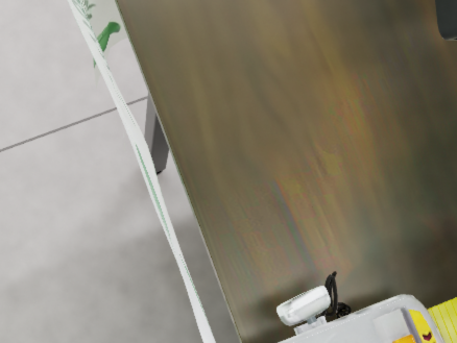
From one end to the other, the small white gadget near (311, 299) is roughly 4.7 centimeters.
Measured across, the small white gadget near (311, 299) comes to 2.9 centimeters.
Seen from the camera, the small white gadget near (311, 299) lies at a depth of 99.2 centimeters.
